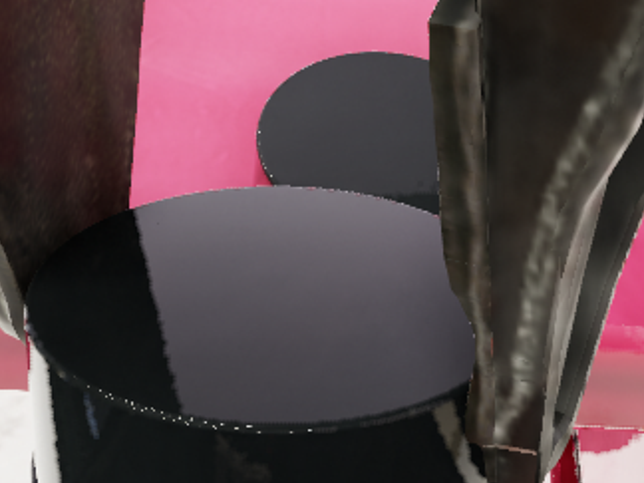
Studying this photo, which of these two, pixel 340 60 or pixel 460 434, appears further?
pixel 340 60

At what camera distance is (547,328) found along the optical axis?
10.8 centimetres

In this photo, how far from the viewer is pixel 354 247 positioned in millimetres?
141

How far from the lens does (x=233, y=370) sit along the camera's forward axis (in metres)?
0.120

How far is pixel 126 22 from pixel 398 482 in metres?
0.055

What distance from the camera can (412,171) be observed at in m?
0.242

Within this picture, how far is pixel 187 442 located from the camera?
0.377 ft

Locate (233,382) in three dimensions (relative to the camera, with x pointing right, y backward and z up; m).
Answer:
(-0.007, -0.119, -0.011)

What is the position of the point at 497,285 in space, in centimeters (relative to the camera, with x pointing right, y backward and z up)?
(1.3, -10.6, -0.3)

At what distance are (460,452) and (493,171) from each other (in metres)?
0.034

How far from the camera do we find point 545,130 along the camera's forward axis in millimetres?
91

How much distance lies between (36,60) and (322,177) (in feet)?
0.365

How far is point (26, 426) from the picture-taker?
1.249ft

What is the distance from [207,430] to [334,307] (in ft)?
0.068

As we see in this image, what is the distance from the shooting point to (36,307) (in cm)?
12.9

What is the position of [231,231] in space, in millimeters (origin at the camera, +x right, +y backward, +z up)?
(-9, -143, 1)

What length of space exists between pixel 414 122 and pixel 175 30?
60 mm

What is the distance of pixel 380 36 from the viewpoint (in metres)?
0.289
